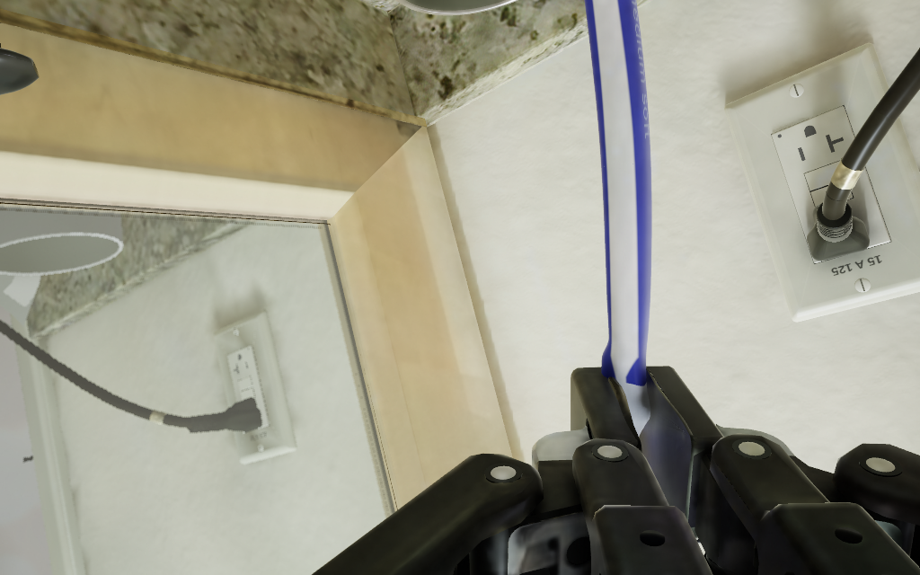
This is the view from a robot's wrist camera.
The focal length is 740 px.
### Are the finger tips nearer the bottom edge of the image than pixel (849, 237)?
Yes.

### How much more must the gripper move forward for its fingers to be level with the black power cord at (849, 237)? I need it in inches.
6.2 inches.

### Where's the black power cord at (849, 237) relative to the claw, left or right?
Right.

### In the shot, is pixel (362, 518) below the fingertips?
Yes.

